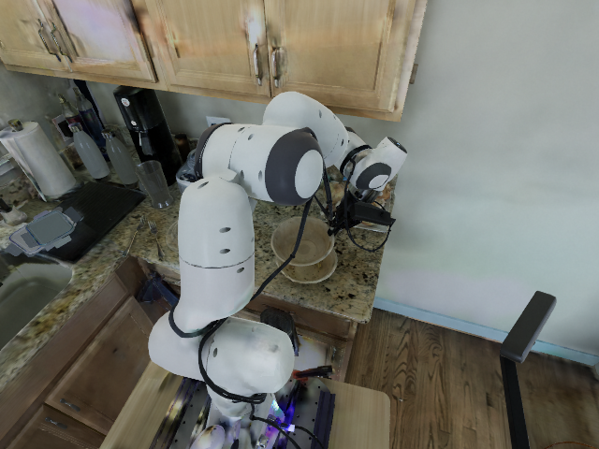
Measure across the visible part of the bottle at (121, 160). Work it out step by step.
Actual size ≈ 28.0 cm
Opposite edges: (106, 129), (135, 188)
Apparent size = √((135 − 106)² + (188 − 129)²) = 66 px
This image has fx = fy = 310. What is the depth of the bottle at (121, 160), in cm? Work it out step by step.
Depth = focal length × actual size ÷ apparent size = 310 × 28.0 ÷ 66 = 131.5 cm
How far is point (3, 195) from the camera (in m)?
1.291
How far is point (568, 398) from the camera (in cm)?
161.5
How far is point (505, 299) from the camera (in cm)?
162.3
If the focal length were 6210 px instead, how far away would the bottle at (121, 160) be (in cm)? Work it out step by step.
Depth = focal length × actual size ÷ apparent size = 6210 × 28.0 ÷ 66 = 2634.5 cm
